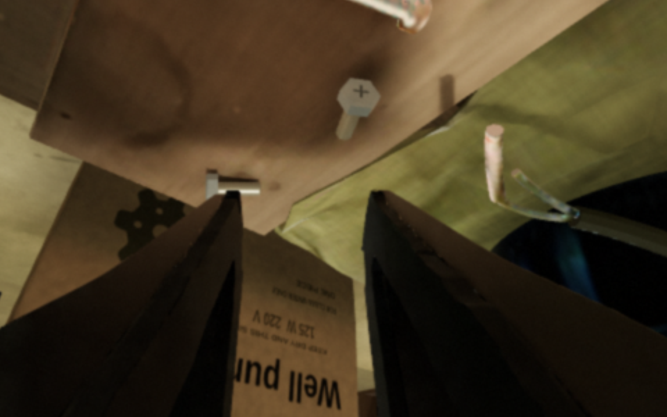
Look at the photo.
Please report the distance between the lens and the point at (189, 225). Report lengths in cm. 5.9 centimeters
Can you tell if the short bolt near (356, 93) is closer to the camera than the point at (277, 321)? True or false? True
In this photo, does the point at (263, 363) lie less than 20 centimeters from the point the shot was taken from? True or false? False
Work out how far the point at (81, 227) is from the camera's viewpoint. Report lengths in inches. 14.0 inches
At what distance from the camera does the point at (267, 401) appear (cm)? 41.8 centimeters
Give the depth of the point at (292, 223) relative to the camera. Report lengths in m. 0.166 meters
